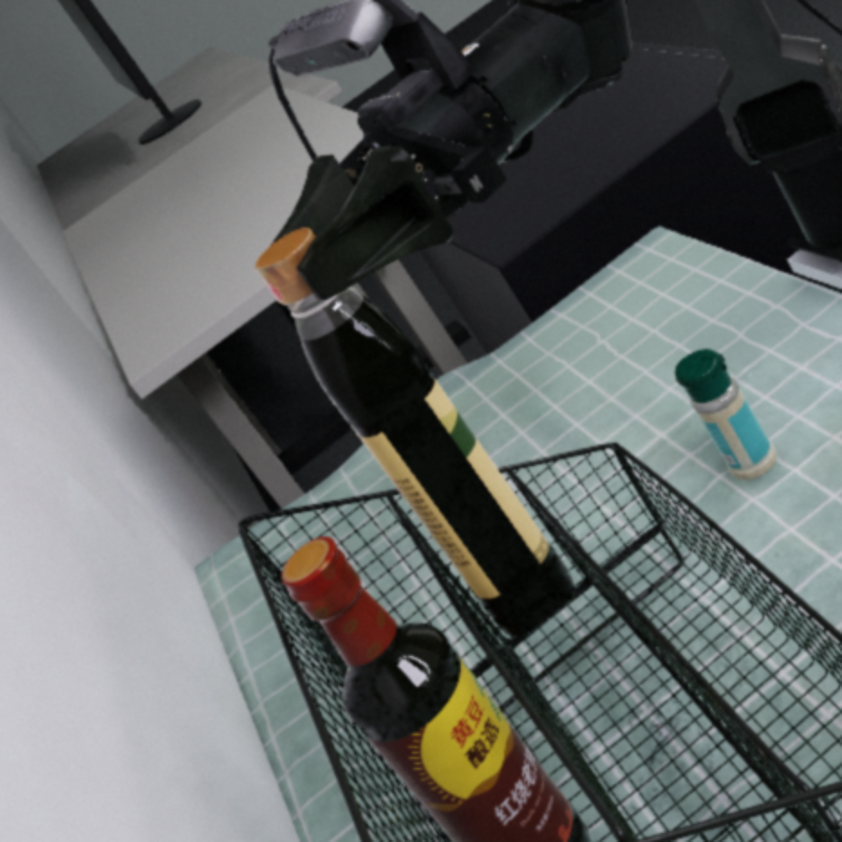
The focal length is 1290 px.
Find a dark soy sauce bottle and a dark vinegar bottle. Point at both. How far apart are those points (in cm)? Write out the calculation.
Dark soy sauce bottle: at (389, 671), depth ~ 63.6 cm
Dark vinegar bottle: at (439, 470), depth ~ 63.9 cm
Offset across the image ~ 10.2 cm
Depth offset = 63.9 - 63.6 = 0.3 cm
Distance = sqrt(offset across the image**2 + depth offset**2) = sqrt(10.2**2 + 0.3**2) = 10.2 cm
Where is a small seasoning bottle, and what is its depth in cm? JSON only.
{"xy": [739, 432], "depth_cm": 94.1}
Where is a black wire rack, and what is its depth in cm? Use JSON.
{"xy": [799, 799], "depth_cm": 52.9}
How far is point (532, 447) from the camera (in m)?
1.158
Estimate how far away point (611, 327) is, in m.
1.258
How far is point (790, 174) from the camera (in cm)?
107.1
